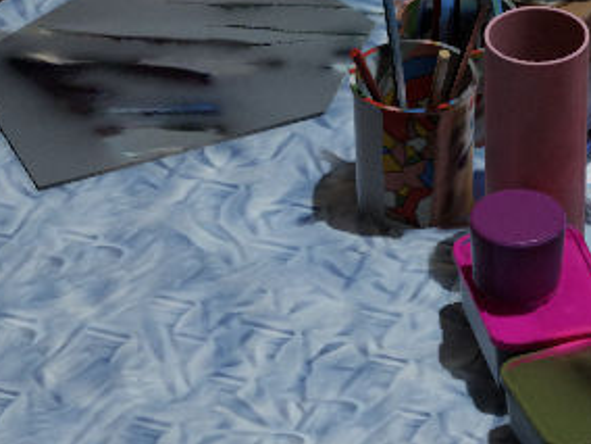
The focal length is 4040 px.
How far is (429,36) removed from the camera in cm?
309.8

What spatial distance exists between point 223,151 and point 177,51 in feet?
0.446

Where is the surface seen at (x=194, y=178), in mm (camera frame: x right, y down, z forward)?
(-76, -33, 3045)

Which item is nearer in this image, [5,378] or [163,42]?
[5,378]

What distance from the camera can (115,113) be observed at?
3109 mm

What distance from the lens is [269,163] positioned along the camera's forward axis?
10.032 feet

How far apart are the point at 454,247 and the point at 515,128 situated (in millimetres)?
96

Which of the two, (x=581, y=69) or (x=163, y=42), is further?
(x=163, y=42)

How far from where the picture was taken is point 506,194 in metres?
2.831

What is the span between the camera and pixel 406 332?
2886 millimetres

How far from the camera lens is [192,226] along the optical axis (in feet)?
9.830

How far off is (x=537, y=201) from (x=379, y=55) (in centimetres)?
22.3

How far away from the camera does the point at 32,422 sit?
2816 mm

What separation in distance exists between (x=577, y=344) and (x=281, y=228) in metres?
0.299

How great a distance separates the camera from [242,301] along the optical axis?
2.921 meters

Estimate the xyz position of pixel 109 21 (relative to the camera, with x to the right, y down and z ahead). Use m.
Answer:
(-0.148, -0.159, 3.212)

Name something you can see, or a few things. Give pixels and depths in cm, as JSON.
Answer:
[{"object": "flat grey sheet", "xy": [173, 44], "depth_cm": 318.3}]
